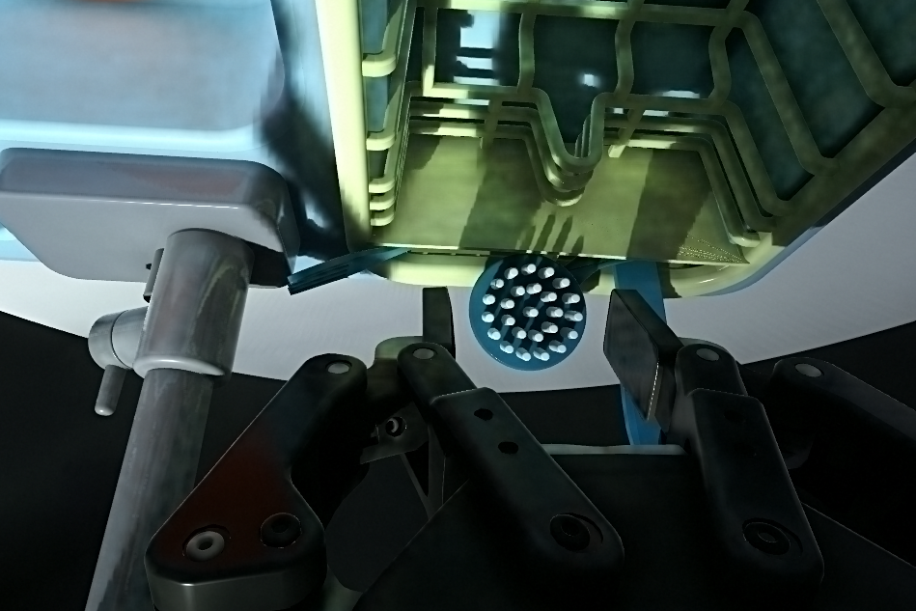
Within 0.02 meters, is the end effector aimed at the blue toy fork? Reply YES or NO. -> NO
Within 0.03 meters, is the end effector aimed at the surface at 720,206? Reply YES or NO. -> NO
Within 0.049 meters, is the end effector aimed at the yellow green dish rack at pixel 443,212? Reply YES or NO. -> YES
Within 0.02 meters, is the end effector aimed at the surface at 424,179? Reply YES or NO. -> NO
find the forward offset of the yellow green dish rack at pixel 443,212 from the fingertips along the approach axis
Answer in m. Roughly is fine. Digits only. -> 0.03
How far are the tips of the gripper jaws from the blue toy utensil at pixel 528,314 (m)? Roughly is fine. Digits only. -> 0.01
